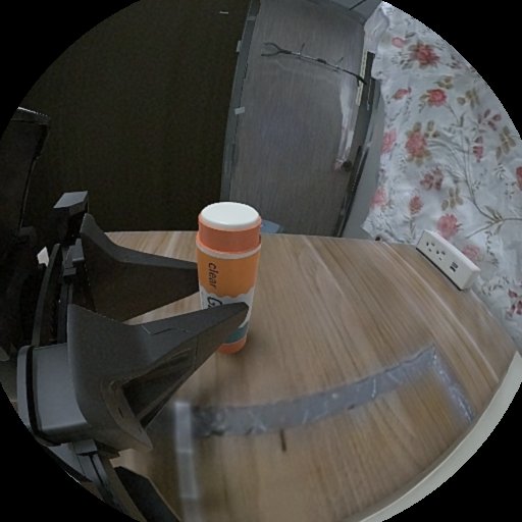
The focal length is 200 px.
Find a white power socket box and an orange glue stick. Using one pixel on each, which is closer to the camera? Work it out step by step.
White power socket box: pixel (440, 257), depth ≈ 26.3 cm
Orange glue stick: pixel (230, 266), depth ≈ 7.6 cm
Compare the depths: 7.6 < 26.3
Closer to the camera: orange glue stick
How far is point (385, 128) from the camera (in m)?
0.430
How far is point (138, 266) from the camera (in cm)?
7.9
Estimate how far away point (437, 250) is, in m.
0.270
